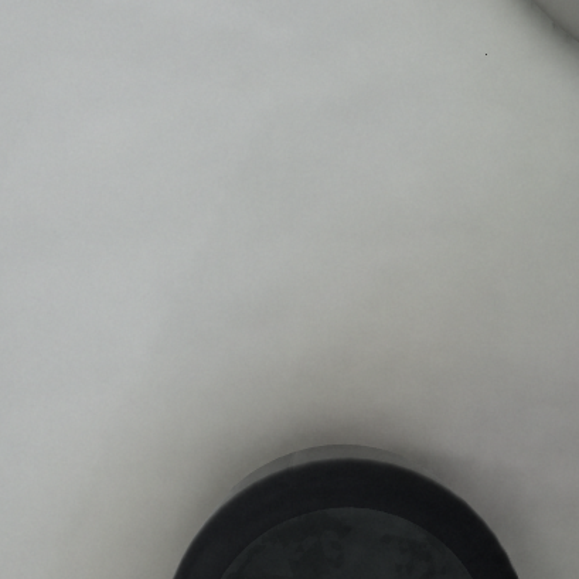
<question>Camera view: the point at (532, 554) left or right of the gripper?</question>
<answer>right</answer>
<question>Self-check: in my camera frame, up or down to aim at the point at (532, 554)?</question>
<answer>down</answer>
<question>how far to the point at (34, 467) from the fingertips
Roughly is fine.</question>
<answer>approximately 15 cm</answer>
<question>How far past the fingertips, in the pointing direction, is the point at (532, 554)? Roughly is fine.</question>
<answer>approximately 10 cm</answer>
